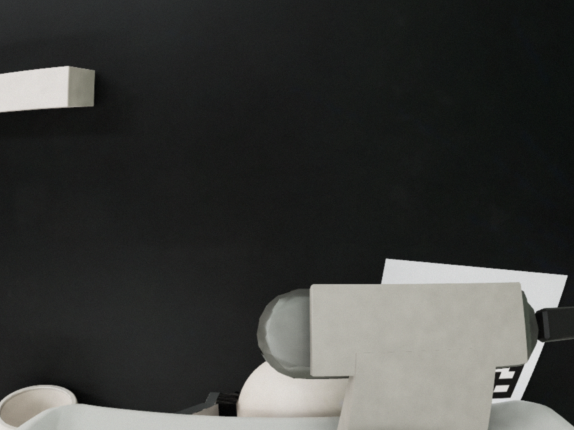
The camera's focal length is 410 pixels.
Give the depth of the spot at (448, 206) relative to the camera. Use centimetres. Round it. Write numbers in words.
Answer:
Twenty-one centimetres.
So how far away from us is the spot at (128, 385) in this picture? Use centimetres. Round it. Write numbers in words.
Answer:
Twenty-four centimetres.
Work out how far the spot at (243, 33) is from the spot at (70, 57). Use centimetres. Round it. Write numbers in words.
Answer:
Ten centimetres.
